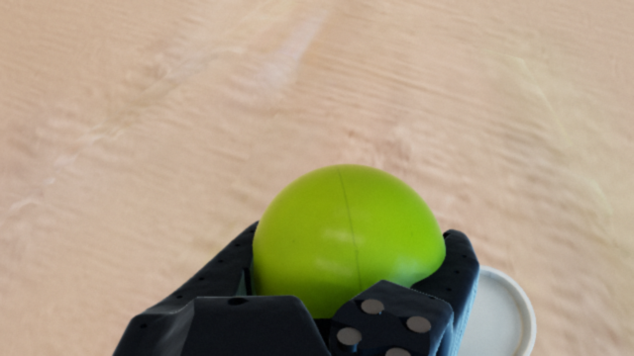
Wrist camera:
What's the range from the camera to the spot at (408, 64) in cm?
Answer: Approximately 31.9 centimeters.
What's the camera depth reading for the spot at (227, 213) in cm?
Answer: Estimated at 28.2 centimeters.
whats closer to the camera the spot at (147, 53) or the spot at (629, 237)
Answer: It's the spot at (629, 237).
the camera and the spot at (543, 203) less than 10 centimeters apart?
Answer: no
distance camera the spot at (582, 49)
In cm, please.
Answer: It's about 32.3 centimeters away.
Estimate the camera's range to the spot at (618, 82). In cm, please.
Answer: Around 31.3 centimeters.
